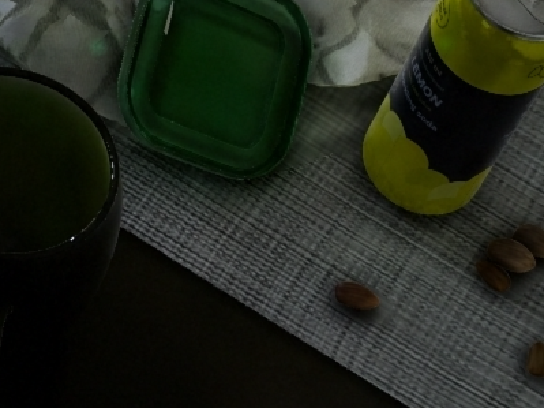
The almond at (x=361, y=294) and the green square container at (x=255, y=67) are 5 inches apart.
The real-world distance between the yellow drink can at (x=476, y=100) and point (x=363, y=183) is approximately 4 inches.
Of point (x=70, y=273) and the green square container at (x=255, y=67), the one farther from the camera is the green square container at (x=255, y=67).
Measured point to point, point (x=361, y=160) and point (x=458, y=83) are 4 inches apart.
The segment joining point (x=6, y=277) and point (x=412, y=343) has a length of 9 inches.
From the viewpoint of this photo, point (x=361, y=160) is 43 inches away.
